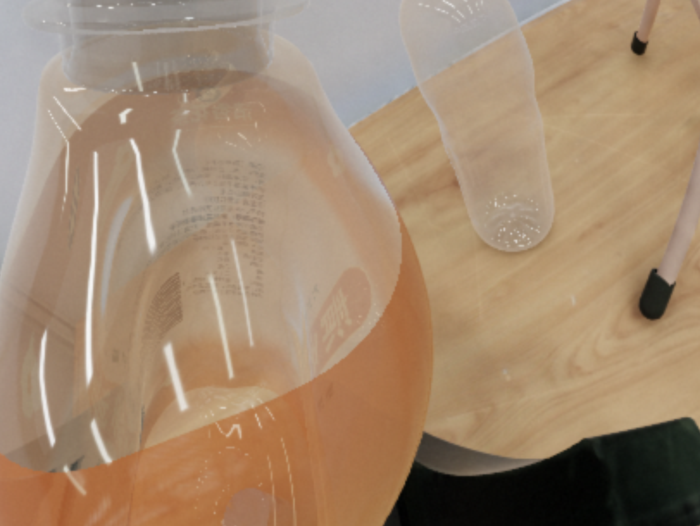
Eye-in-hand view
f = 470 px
I need the actual distance from the point at (618, 313) to the clear bottle at (500, 147), not the on-screen one. Round it.

about 12cm

Determine whether the point at (618, 313) is positioned farther from the camera than the point at (593, 57). True or false?

false

Need the farther of the point at (433, 423) and the point at (366, 95) from the camera.

the point at (366, 95)

I'd like the distance from the camera to the clear bottle at (500, 147). Round it.

about 24cm

Say how far the point at (547, 509) is from the point at (407, 482). Round it.

about 4cm

Please report the distance between the lens and the point at (407, 482). Round it.

about 8cm

Report the point-to-point distance between the point at (16, 112) and the point at (366, 95). Round it.

about 37cm

